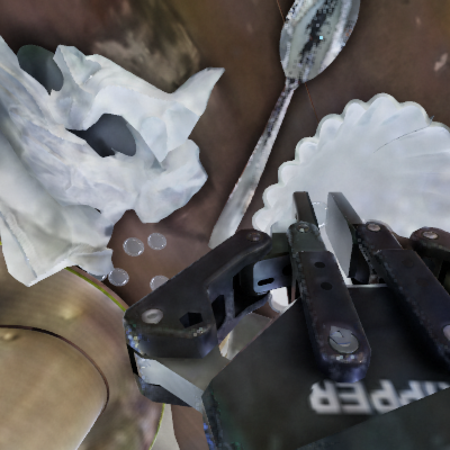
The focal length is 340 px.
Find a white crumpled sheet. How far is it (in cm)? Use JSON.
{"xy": [60, 226], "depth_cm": 26.7}
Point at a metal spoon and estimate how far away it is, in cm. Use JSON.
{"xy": [302, 33], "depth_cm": 21.6}
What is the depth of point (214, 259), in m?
0.108
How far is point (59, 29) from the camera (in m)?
0.218
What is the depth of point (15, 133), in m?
0.224
